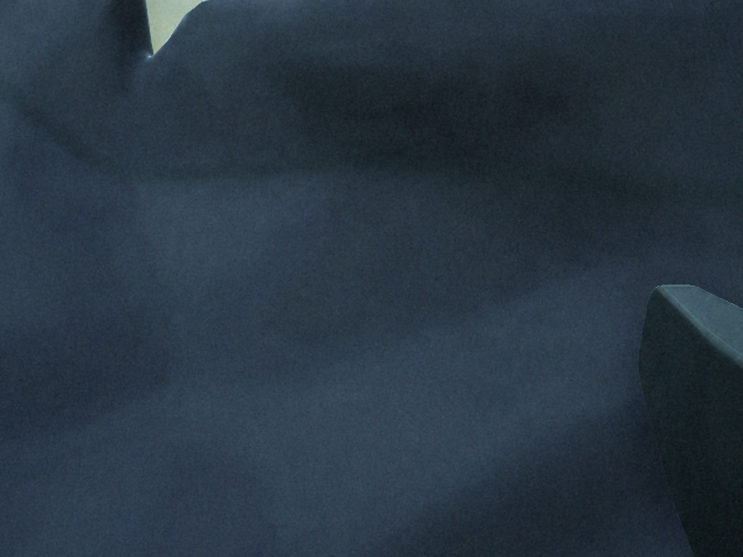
In the wrist view, the vertical jog that puts the tool tip in line with the surface at (56, 470) is 24 mm down.
Distance from the claw tips to the surface at (559, 380) is estimated at 48 mm.
The forward distance from the fingertips along the tool axis to the surface at (56, 470) is 7 mm.
